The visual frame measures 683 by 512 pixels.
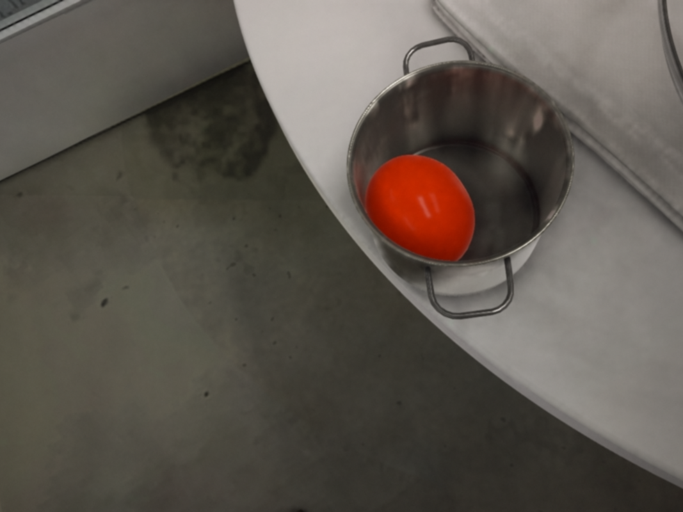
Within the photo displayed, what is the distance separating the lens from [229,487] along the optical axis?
94.8 cm

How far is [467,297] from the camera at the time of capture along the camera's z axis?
278 mm

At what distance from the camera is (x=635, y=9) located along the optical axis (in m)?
0.300

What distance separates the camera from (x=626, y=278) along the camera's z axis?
26.8 centimetres

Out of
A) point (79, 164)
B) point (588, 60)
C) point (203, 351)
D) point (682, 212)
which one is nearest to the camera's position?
point (682, 212)

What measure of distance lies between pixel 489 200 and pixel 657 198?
8.1cm

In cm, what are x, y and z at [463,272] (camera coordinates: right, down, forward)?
(5.2, 0.7, 23.2)

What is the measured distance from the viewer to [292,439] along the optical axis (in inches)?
37.54

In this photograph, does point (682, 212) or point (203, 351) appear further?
point (203, 351)

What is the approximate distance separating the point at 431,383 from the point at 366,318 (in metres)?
0.162

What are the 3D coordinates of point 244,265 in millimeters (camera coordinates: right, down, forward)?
(-191, 18, 1062)

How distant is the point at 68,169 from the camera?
3.929 feet

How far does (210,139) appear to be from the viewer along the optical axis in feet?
3.797

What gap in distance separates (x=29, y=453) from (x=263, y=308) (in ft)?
1.718

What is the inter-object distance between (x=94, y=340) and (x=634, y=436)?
40.75 inches

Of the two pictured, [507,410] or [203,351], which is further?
[203,351]

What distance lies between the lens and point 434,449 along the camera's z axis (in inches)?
35.84
